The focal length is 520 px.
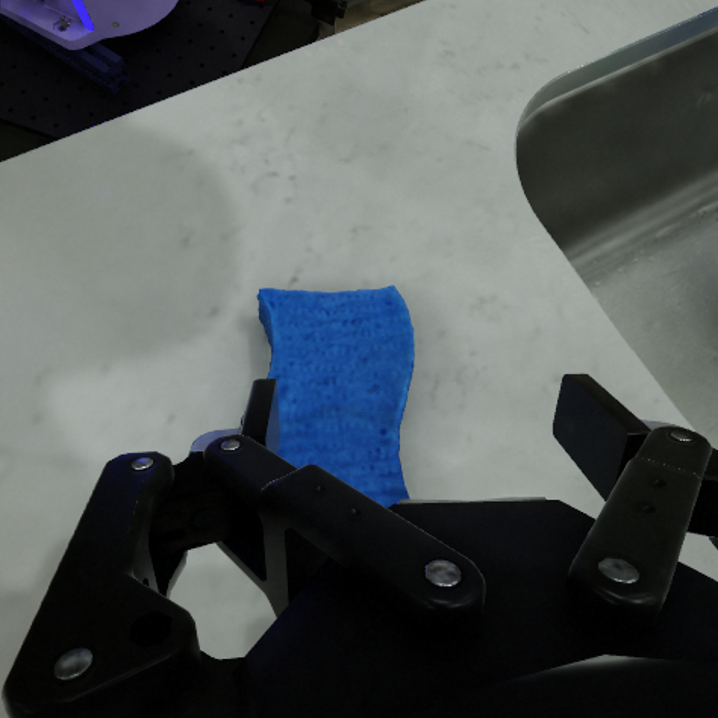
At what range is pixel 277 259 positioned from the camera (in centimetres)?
27.8

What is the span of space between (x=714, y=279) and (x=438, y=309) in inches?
19.40

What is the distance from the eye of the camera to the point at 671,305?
0.590 m

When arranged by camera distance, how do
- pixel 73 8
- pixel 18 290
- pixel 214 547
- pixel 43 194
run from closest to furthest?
pixel 214 547
pixel 18 290
pixel 43 194
pixel 73 8

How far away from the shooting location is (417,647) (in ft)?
0.221

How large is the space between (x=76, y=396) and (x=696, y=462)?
0.242 m

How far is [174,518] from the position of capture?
0.106m

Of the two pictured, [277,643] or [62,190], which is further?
[62,190]

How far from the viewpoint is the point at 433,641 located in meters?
0.068

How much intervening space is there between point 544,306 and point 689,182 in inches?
18.66

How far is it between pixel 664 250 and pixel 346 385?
1.742 ft

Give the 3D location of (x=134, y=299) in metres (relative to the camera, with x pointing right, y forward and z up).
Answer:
(-0.116, 0.261, 0.030)

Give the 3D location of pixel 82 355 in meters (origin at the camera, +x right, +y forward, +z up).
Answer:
(-0.137, 0.247, 0.002)

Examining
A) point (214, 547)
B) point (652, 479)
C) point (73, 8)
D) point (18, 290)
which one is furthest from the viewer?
point (73, 8)

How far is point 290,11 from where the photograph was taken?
24.02 inches

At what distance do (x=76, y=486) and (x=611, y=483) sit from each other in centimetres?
21.4

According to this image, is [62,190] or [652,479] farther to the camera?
[62,190]

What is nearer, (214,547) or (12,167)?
(214,547)

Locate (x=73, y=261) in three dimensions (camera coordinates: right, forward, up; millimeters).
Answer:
(-150, 266, 51)

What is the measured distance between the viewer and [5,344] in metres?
0.244

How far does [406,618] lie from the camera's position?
0.072m

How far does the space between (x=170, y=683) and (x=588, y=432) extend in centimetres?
12.1

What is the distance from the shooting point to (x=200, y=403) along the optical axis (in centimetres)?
24.3
